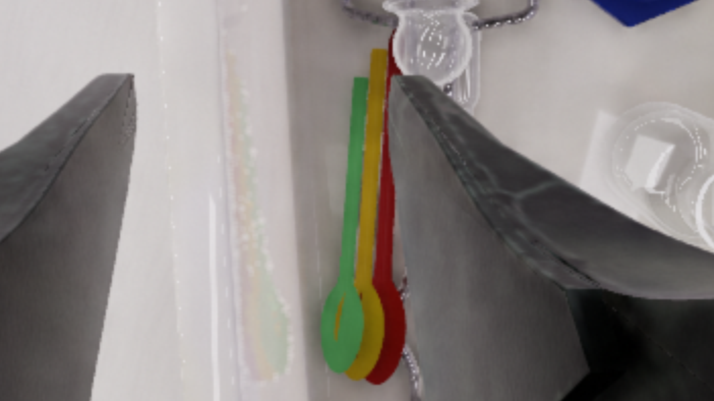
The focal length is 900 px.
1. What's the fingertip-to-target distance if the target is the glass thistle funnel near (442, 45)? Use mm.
193 mm
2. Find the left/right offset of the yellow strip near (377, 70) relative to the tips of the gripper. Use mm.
right by 44 mm
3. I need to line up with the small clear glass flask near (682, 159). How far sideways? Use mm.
right by 145 mm
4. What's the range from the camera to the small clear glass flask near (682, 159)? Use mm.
312 mm
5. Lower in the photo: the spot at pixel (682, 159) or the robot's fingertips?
the spot at pixel (682, 159)
